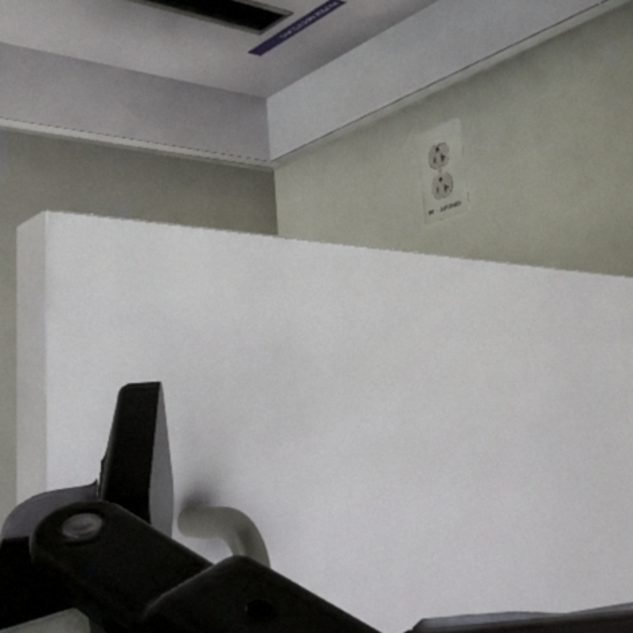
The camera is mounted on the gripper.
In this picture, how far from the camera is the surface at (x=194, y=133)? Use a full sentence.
The surface at (x=194, y=133) lies at roughly 1.340 m from the camera.
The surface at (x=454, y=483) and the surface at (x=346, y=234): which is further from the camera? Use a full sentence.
Between the surface at (x=454, y=483) and the surface at (x=346, y=234), the one lying at greater depth is the surface at (x=346, y=234).
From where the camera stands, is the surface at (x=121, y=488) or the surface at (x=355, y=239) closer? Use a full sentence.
Looking at the surface at (x=121, y=488) and the surface at (x=355, y=239), what sits nearer the lens is the surface at (x=121, y=488).
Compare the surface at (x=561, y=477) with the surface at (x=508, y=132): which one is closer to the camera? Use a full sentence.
Between the surface at (x=508, y=132) and the surface at (x=561, y=477), the nearer to the camera turns out to be the surface at (x=561, y=477).
